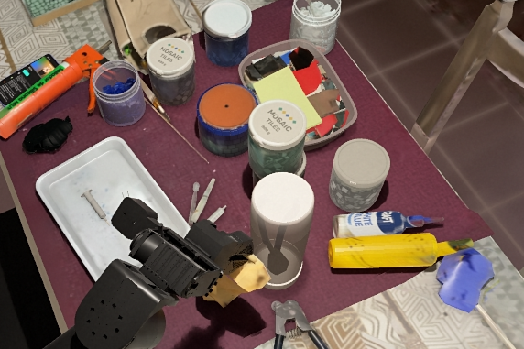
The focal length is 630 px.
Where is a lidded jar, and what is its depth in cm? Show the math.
Pixel: (345, 195)
Endpoints: (329, 186), (377, 197)
Span in the image = √((377 − 329)² + (197 − 186)²) = 49 px
Actual span ≈ 9.4 cm
Depth = focal length × actual span / span in the image = 630 × 9.4 / 49 = 120.9 cm
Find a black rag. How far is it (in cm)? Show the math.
Pixel: (51, 130)
Endpoints: (22, 146), (73, 127)
Span in the image = √((73 − 22)² + (146 − 127)²) = 54 px
Actual span ≈ 11.7 cm
Depth = focal length × actual span / span in the image = 630 × 11.7 / 54 = 136.5 cm
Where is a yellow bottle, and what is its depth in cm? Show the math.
Pixel: (365, 256)
Endpoints: (328, 254), (454, 247)
Span in the image = √((454 − 328)² + (254 − 247)²) = 126 px
Actual span ≈ 23.4 cm
Depth = focal length × actual span / span in the image = 630 × 23.4 / 126 = 117.0 cm
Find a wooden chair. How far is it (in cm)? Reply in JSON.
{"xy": [424, 130], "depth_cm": 137.0}
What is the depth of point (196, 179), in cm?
131.9
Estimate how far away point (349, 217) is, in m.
1.196
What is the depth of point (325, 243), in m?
1.232
